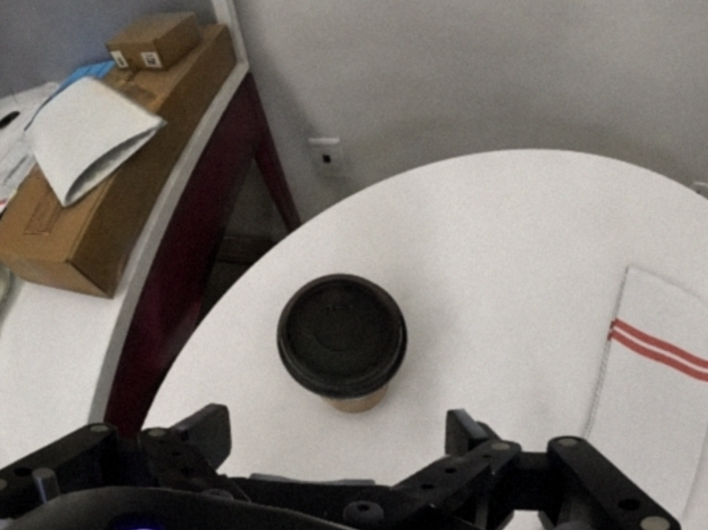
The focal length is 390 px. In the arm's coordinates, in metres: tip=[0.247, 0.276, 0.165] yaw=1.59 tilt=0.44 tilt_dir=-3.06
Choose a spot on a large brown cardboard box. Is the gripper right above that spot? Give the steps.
Large brown cardboard box: at (44, 256)
Going straight down, the gripper lands at: (359, 442)
Offset right in the picture ≈ -0.313 m
Offset up in the picture ≈ 0.129 m
Picture right, in the arm's axes = (cos(yaw), sin(yaw)) = (cos(1.59), sin(1.59)) = (-0.019, 1.000)
Picture up, in the arm's axes = (-sin(yaw), cos(yaw)) = (-1.000, -0.019)
Move = offset right × picture right + offset up × picture up = -0.313 × (-0.019, 1.000) + 0.129 × (-1.000, -0.019) = (-0.123, -0.315) m
Target = tip + move = (0.247, 0.276) + (-0.123, -0.315) = (0.124, -0.039) m
Length of the move = √((-0.123)² + (-0.315)²) = 0.338 m
Lined up (within 0.02 m)? 0.338 ≥ 0.02, so no
